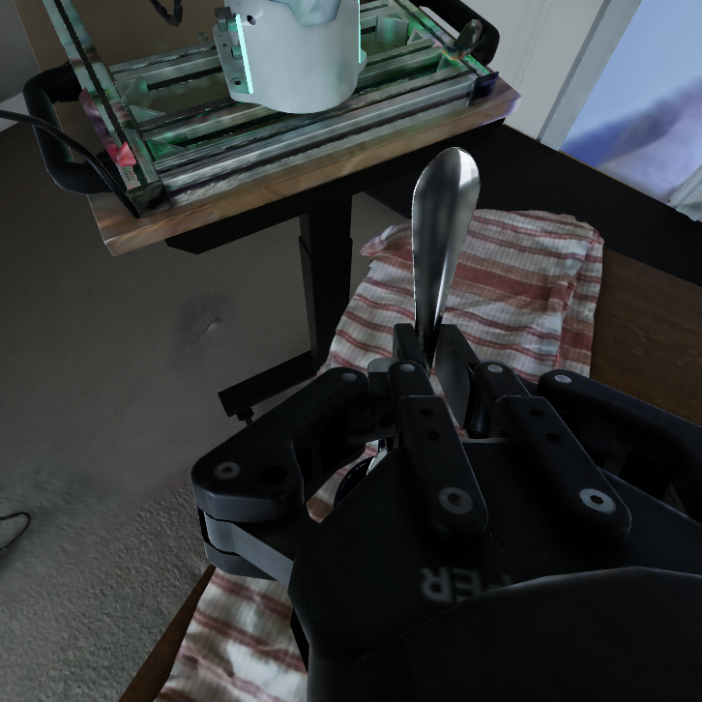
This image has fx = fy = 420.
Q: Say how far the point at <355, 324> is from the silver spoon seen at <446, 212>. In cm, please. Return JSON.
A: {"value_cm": 34.2}
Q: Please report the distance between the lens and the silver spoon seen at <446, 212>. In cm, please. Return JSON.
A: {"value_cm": 14.0}
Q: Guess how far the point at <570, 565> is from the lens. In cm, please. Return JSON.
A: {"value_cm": 7.0}
